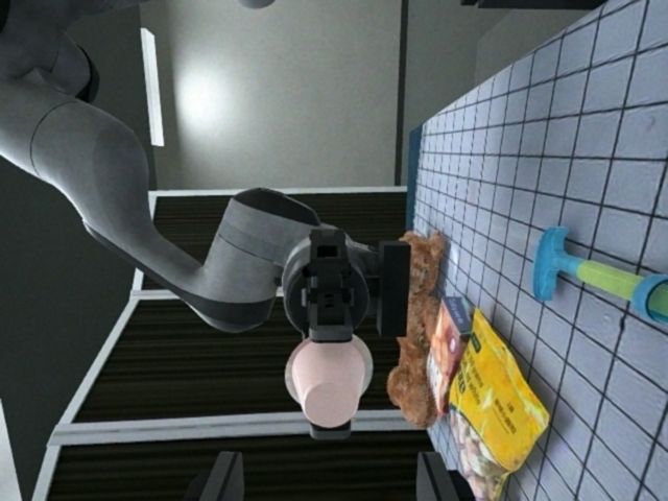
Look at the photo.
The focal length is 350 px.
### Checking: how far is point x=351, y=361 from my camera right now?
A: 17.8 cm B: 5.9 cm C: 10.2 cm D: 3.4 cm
A

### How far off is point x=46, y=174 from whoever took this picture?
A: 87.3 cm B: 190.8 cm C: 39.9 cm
C

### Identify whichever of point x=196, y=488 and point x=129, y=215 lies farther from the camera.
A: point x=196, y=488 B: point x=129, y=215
B

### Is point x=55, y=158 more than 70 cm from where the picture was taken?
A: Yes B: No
B

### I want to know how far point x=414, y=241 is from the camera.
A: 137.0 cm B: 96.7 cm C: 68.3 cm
C

